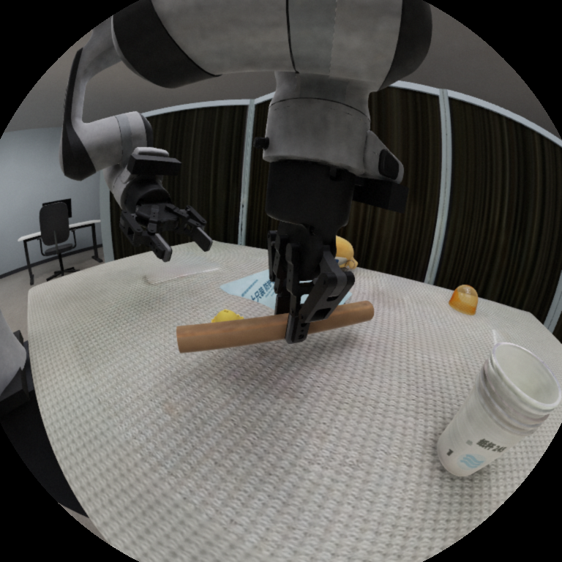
For this photo, is the spot at [142, 177] or the brown wooden rolling pin seen at [200, 338] closer to the camera?
Options: the spot at [142, 177] | the brown wooden rolling pin seen at [200, 338]
Answer: the brown wooden rolling pin seen at [200, 338]
Measured from the camera, is the spot at [396, 225] farther than the orange translucent dome seen at [467, 293]?
Options: No | Yes
Answer: Yes
Any idea how far the orange translucent dome seen at [467, 293] is from the spot at [396, 225]?
Options: 62.2 cm | 36.1 cm
Answer: 36.1 cm
Judging by depth only, is the spot at [470, 212] nearer to the viewer than the spot at [263, 167]?
Options: Yes | No
Answer: Yes
How far apart are the spot at [142, 177] and the brown wooden rolling pin seen at [200, 338] in real space, point to point?
Options: 49.0 cm | 29.3 cm
Answer: 29.3 cm
If I'm looking through this camera, how far away is the spot at [129, 129]?
Options: 13.7 cm | 23.6 cm
Answer: 23.6 cm
